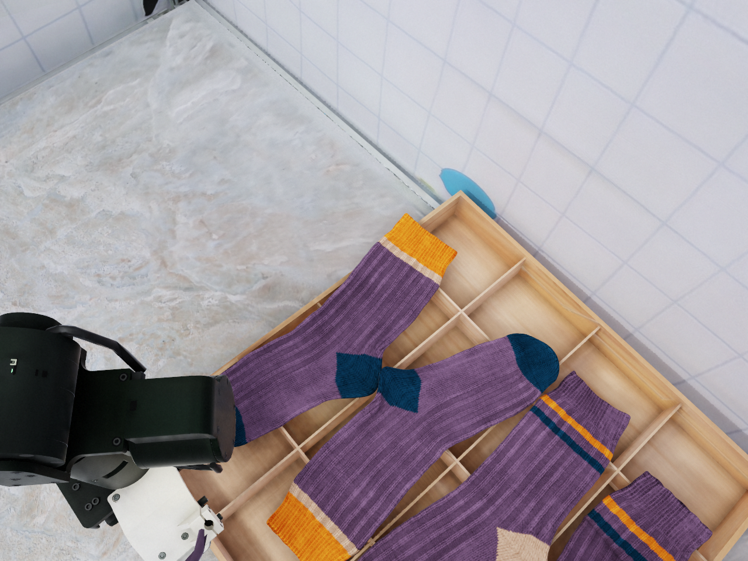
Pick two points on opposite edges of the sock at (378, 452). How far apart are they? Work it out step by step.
Real span ≈ 30.5 cm
Edges: (279, 537), (519, 333)
Apparent span = √((519 − 279)² + (537 − 333)²) = 315 px
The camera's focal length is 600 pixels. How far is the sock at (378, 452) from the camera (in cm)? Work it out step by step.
Distance from the camera = focal length × real span ÷ apparent span = 600 × 30.5 ÷ 315 = 58.1 cm
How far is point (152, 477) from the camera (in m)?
0.45
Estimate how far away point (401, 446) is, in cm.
57.2
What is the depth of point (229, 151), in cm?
78.0
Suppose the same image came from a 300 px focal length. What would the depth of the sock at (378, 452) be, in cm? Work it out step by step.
Distance from the camera = focal length × real span ÷ apparent span = 300 × 30.5 ÷ 315 = 29.0 cm
